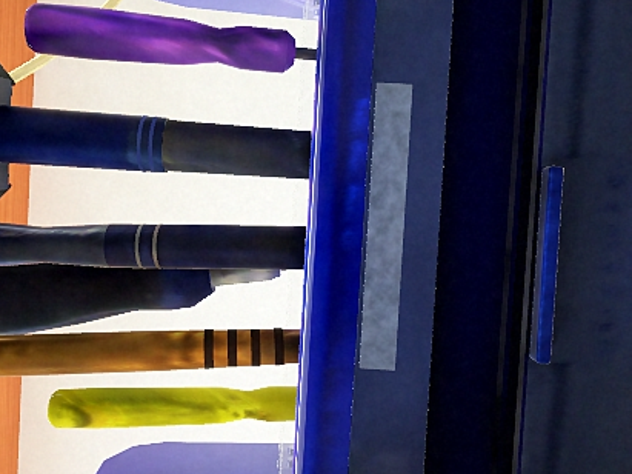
Is the orange-brown precision screwdriver at pixel (80, 356) more distant from the camera than 60 mm? (yes/no)

Yes

Is the dark blue screwdriver at pixel (103, 245) more distant from the camera than 100 mm? (yes/no)

Yes

Is the small purple screwdriver at pixel (269, 51) more distant from the camera than 80 mm? (yes/no)

Yes

Is pixel (455, 362) more distant from the camera than 60 mm? (yes/no)

Yes

Is the small yellow handled screwdriver at pixel (159, 407) more distant from the camera than 200 mm? (yes/no)

No

